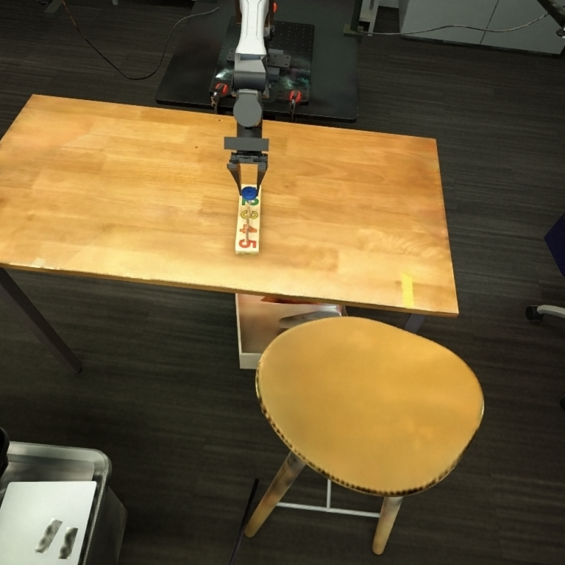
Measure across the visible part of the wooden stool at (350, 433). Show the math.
Actual size: about 34.9 cm
Edge pixels: (268, 422), (467, 449)
Size in the image = sqrt((467 - 268)^2 + (449 - 422)^2) = 201 px
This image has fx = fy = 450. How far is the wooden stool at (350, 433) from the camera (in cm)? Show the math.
Distance from the camera = focal length * actual size / size in the image = 450 * 34.9 / 201 = 78.1 cm
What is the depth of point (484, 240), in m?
2.15
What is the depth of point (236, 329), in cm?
180.2
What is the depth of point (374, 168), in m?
1.23
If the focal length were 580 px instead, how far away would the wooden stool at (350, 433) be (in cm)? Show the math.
Distance from the camera = focal length * actual size / size in the image = 580 * 34.9 / 201 = 100.7 cm
